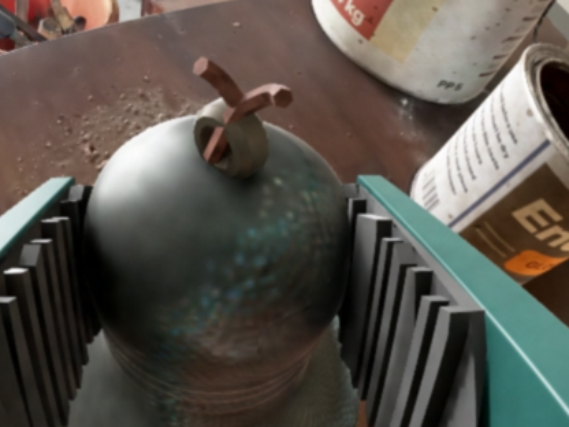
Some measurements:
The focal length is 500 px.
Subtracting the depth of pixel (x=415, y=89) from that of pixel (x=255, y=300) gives -0.32 m.
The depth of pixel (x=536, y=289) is 0.33 m.
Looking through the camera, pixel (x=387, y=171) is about 0.34 m away.
